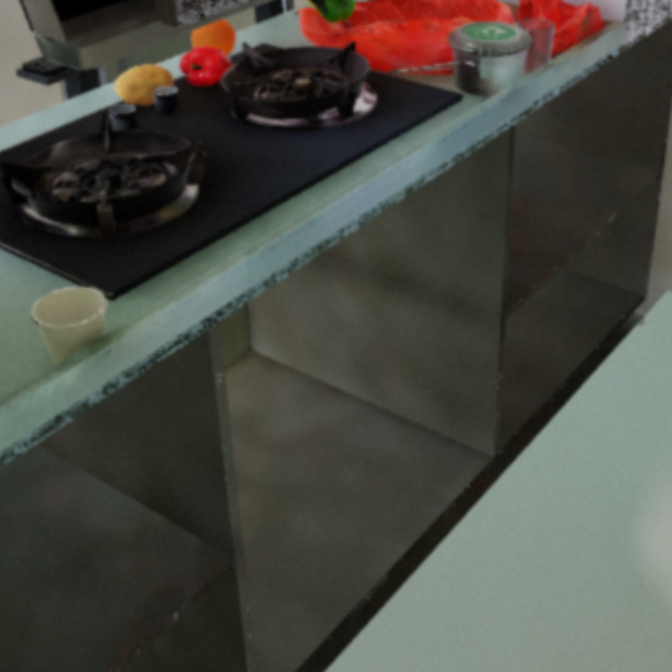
depth at the steel lunch tin at [491, 52] = 1.66m.
the short cream paper cup at [70, 315] camera range = 1.16m.
estimated depth of the pan stand at [290, 108] = 1.60m.
estimated 3D distance, the steel lunch tin at [491, 52] to the pan stand at [290, 108] = 0.34m.
the tan toy potato at [145, 77] depth from viewpoint = 1.68m.
the spot at [251, 332] depth value = 2.36m.
